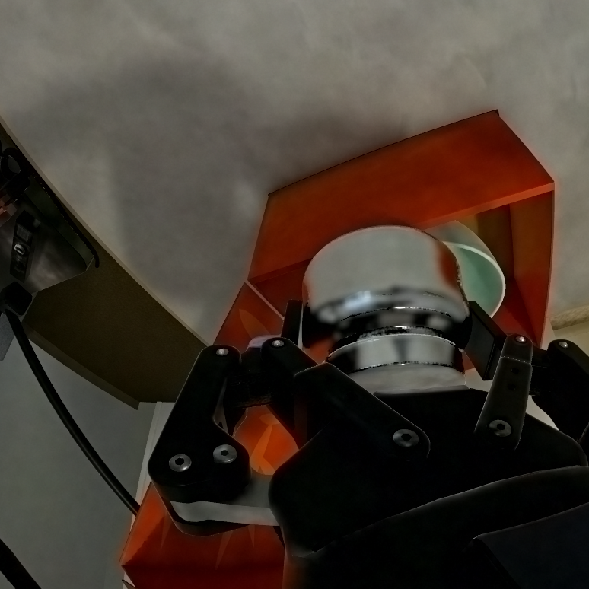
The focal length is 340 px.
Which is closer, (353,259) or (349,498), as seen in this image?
(349,498)

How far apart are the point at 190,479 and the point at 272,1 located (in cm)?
24.4

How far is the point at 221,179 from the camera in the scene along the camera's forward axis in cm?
28.0

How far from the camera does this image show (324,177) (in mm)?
255

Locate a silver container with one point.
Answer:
(399, 279)

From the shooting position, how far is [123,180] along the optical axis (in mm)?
287

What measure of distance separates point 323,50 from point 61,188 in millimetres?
293

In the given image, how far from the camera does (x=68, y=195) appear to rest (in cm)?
30.3

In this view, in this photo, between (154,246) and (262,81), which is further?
(154,246)

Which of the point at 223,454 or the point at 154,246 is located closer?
the point at 223,454

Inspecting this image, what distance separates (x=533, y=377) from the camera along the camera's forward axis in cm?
10.8

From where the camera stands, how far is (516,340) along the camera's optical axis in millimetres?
110

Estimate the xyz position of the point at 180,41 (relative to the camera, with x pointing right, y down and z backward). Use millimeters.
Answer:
(-84, -173, -185)

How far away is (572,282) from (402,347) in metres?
0.376

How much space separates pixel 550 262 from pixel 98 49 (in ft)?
1.188

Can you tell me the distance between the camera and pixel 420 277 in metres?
0.126

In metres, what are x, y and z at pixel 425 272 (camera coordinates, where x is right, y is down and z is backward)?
(0.051, -0.008, -0.128)

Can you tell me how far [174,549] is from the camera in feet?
0.556
